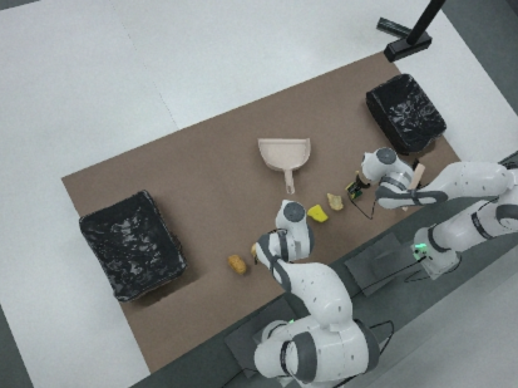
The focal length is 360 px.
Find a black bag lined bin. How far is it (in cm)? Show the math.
Location: (117, 234)
Endpoints: (113, 204), (156, 287)
Apparent span = sqrt((156 - 113)**2 + (287 - 204)**2) = 93 px
Physical span ~ 33.1 cm
Depth = focal length * physical span / apparent span = 360 * 33.1 / 93 = 128.1 cm
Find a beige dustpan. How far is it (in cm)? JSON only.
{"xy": [292, 151], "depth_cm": 157.4}
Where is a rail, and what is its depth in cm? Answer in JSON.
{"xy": [389, 25], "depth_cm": 185.6}
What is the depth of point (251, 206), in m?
1.464
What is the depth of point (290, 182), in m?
1.456
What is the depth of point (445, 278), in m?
2.374
